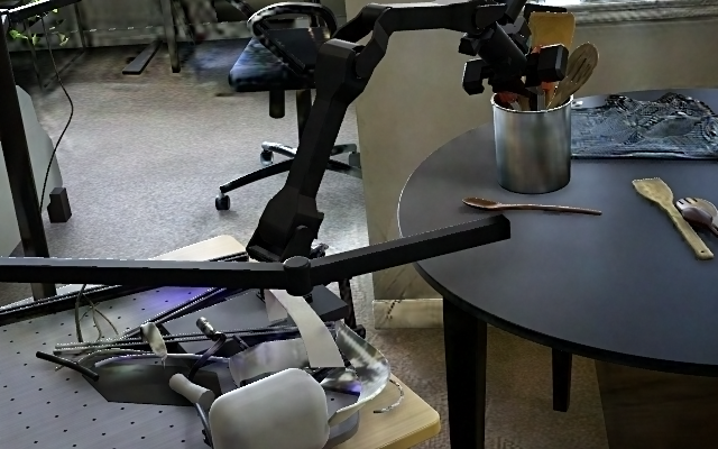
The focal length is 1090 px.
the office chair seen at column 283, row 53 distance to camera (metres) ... 3.3
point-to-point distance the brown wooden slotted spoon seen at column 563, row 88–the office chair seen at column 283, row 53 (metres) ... 1.6
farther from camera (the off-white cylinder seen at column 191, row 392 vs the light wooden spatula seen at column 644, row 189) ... light wooden spatula
